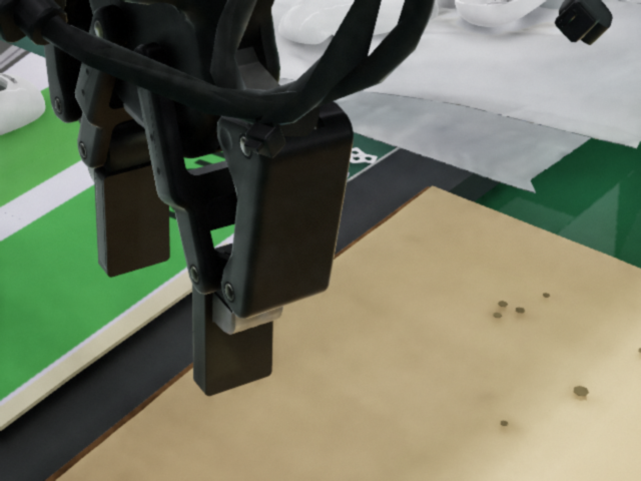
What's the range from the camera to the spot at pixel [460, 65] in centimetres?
76.1
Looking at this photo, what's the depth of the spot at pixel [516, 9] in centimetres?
79.9
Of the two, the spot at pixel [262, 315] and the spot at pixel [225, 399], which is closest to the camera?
spot at pixel [262, 315]
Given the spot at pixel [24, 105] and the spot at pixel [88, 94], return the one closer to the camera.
spot at pixel [88, 94]
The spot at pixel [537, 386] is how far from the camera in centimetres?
56.9
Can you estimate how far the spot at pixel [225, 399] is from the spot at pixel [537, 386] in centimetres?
11.4
